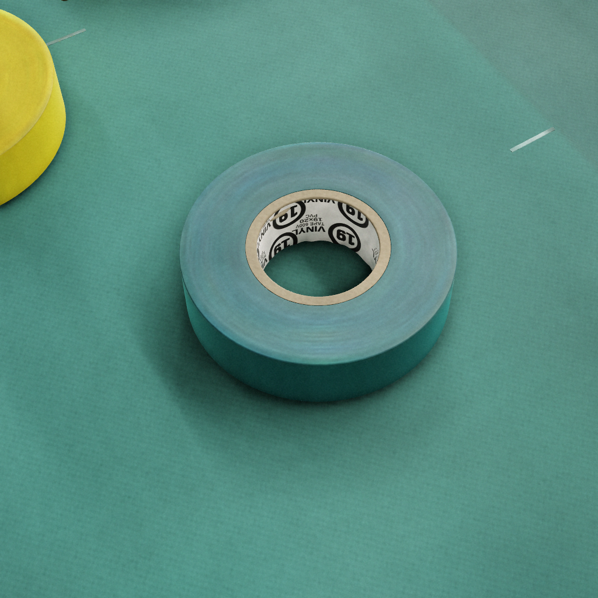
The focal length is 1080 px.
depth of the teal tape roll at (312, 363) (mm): 261
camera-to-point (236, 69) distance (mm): 346
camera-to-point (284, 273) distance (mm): 301
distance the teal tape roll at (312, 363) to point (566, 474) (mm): 68
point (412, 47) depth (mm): 352
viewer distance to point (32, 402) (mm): 279
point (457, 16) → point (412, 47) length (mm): 45
